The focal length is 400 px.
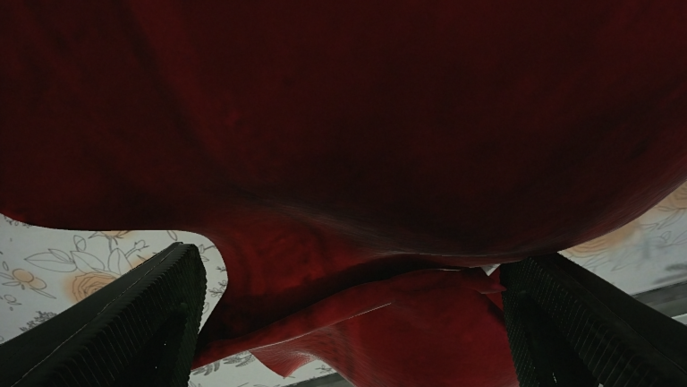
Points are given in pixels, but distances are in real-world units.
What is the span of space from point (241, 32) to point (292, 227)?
55 millimetres

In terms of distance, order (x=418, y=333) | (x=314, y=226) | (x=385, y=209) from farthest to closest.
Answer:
(x=418, y=333), (x=314, y=226), (x=385, y=209)

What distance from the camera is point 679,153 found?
2.39 inches

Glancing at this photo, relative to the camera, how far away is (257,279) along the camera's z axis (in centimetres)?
10.1

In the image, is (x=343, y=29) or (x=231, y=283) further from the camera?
(x=231, y=283)

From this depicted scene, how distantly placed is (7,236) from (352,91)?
23.6 centimetres

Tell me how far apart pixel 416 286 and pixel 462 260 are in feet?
0.043

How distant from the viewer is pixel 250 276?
3.99 inches

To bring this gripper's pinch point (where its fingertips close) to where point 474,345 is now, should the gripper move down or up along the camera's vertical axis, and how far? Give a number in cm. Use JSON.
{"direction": "down", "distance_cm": 2.2}

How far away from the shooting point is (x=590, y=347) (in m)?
0.064

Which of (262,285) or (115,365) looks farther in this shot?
(262,285)

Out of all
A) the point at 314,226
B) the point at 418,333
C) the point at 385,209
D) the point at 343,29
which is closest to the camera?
the point at 343,29

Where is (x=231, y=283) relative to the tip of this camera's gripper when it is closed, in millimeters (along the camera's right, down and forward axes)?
(-32, 6, 3)

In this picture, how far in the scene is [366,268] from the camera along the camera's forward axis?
0.346ft

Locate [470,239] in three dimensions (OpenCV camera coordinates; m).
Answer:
(0.021, 0.008, 0.068)

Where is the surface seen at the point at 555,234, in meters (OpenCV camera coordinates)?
(0.037, 0.007, 0.071)

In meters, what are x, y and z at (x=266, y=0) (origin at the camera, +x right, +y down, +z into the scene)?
(-0.008, -0.019, 0.039)

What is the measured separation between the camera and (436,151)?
49 millimetres

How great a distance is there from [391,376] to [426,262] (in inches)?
1.66

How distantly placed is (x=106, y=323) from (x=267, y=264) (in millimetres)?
40

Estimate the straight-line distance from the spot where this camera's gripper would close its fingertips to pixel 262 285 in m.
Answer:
0.024

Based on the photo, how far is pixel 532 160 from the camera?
52mm

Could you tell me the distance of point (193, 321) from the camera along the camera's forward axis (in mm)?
96

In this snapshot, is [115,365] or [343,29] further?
[115,365]

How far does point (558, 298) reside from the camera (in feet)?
0.243

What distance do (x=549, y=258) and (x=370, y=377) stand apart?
7.3 centimetres

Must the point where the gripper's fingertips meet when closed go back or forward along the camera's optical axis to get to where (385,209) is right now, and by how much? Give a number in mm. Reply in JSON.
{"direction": "back", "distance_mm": 40}
